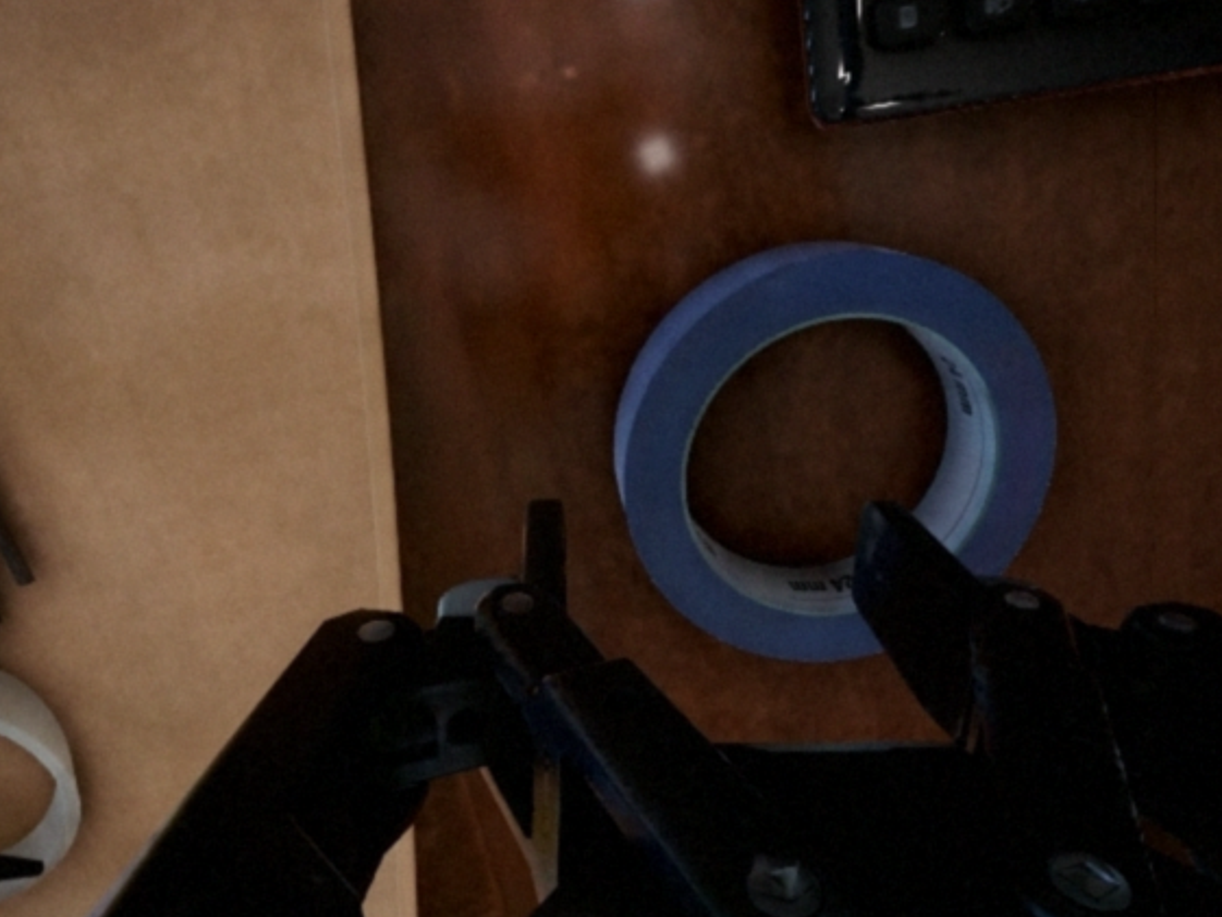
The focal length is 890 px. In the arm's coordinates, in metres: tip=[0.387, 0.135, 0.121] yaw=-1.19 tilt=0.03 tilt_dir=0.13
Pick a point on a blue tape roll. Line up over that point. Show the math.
Blue tape roll: at (1000, 486)
Spot straight below the gripper: (670, 456)
Offset right in the image ≈ 0.085 m
Offset up in the image ≈ -0.008 m
Image right, in the arm's axes = (cos(yaw), sin(yaw)) = (cos(-1.19), sin(-1.19)) = (0.372, -0.928)
Image up, in the arm's axes = (-sin(yaw), cos(yaw)) = (0.928, 0.372)
Move = offset right * image right + offset up * image up = 0.085 * (0.372, -0.928) + (-0.008) * (0.928, 0.372) = (0.024, -0.082) m
Goal = tip + move = (0.387, 0.135) + (0.024, -0.082) = (0.411, 0.053) m
Length of the move = sqrt(0.024^2 + (-0.082)^2) = 0.085 m
Lined up already (within 0.02 m)? 0.085 >= 0.02, so no
